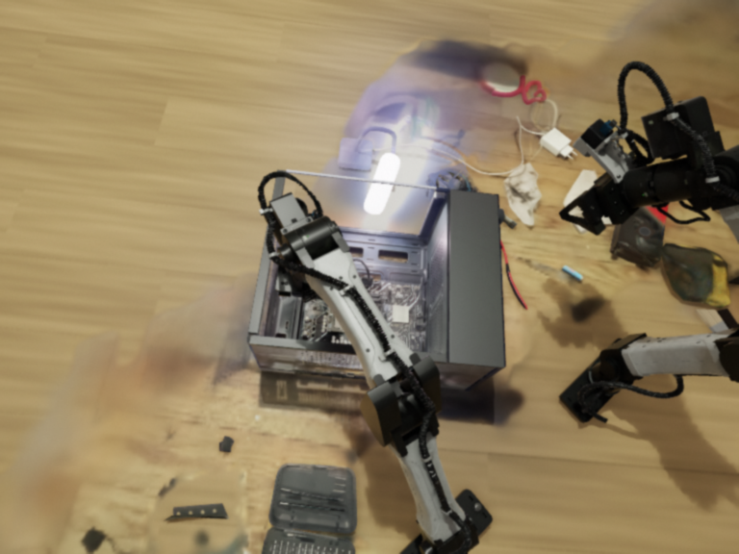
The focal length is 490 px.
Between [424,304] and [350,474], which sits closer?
[350,474]

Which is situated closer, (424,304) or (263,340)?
(263,340)

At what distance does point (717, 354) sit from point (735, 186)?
25.3 cm

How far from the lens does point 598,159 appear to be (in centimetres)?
73.0

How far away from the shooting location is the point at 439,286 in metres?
0.91

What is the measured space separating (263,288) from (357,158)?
0.48 meters

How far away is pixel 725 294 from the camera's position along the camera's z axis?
1.11m

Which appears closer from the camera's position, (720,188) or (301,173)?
(720,188)

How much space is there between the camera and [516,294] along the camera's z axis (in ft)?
3.53

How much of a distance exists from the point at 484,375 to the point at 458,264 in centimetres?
20.2

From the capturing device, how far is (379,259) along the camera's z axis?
3.480 feet

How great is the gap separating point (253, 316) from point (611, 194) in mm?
576

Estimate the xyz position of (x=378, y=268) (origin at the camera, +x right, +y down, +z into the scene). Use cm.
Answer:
(2.0, -1.7, 105.1)

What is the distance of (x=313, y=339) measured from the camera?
96.7cm

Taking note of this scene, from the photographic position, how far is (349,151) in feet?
3.84

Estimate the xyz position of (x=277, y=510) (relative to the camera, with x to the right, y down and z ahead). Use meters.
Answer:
(-0.161, 0.410, 0.864)

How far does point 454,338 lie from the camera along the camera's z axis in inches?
31.73
